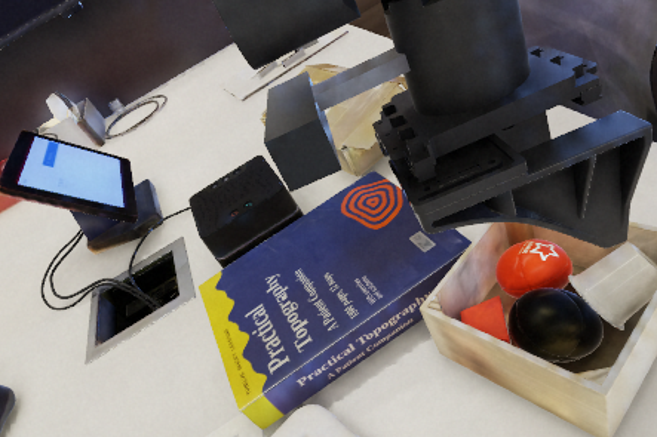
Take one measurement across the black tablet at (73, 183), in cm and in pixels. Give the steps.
Real size ≈ 24.0 cm
Opposite edges: (13, 146), (148, 229)
Size in pixels = √((148 − 13)² + (229 − 146)²) = 158 px
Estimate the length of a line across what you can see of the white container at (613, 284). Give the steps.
Real size ≈ 5.2 cm
Opposite edges: (591, 307), (645, 254)
Size in pixels = √((645 − 591)² + (307 − 254)²) = 76 px
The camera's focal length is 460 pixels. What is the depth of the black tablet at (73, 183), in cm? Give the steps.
Depth = focal length × real size / size in pixels = 460 × 24.0 / 158 = 69.9 cm
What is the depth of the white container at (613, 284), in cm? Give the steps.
Depth = focal length × real size / size in pixels = 460 × 5.2 / 76 = 31.5 cm
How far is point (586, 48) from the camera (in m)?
0.761
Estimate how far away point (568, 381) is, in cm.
26.9
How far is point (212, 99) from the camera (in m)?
1.122
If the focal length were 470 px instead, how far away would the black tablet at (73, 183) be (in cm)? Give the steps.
Depth = focal length × real size / size in pixels = 470 × 24.0 / 158 = 71.4 cm
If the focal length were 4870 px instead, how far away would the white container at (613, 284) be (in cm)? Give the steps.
Depth = focal length × real size / size in pixels = 4870 × 5.2 / 76 = 333.2 cm
